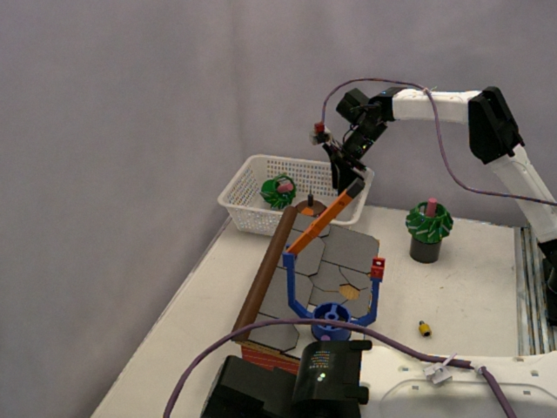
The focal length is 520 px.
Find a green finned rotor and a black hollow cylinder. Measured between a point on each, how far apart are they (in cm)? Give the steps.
Green finned rotor: pixel (271, 186), depth ≈ 142.8 cm
Black hollow cylinder: pixel (426, 249), depth ≈ 118.8 cm
Gap across the image ≈ 38.8 cm
Depth gap = 142.8 - 118.8 = 24.0 cm
Straight-line distance = sqrt(gap across the image^2 + depth gap^2) = sqrt(38.8^2 + 24.0^2) = 45.6 cm
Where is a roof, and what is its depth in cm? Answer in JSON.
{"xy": [307, 240], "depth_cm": 76.9}
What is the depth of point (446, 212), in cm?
115.7
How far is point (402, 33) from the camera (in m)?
1.212
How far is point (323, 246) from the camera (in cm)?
105.8
